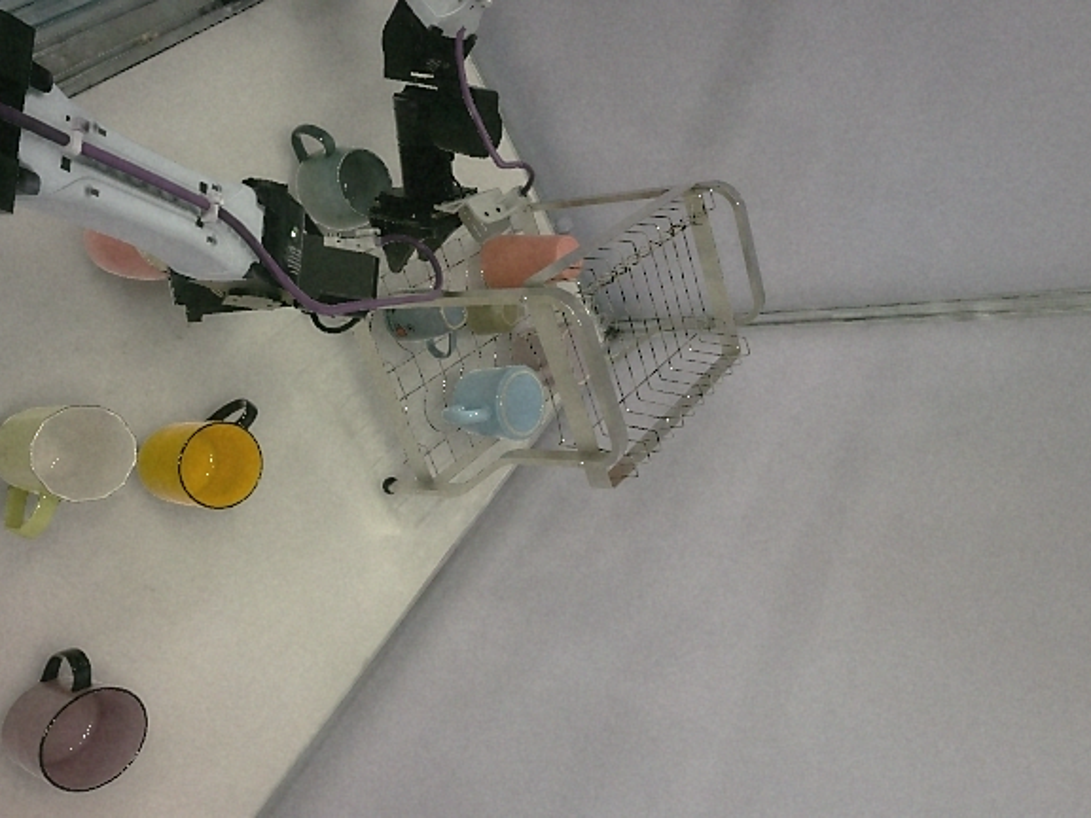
the light blue cup at [504, 411] / the mauve cup at [74, 722] distance - 22.1 in
the mauve cup at [74, 722] compared to the light blue cup at [504, 411], nearer - the mauve cup
the light blue cup at [504, 411] width - 5.0 in
proximity winner the yellow cup at [207, 480] vs the light green cup at [74, 466] - the light green cup
point-to-point distance the yellow cup at [207, 480]–the light green cup at [74, 466] - 5.6 in
sensor-to-silver dish rack at [548, 302] distance - 32.9 in
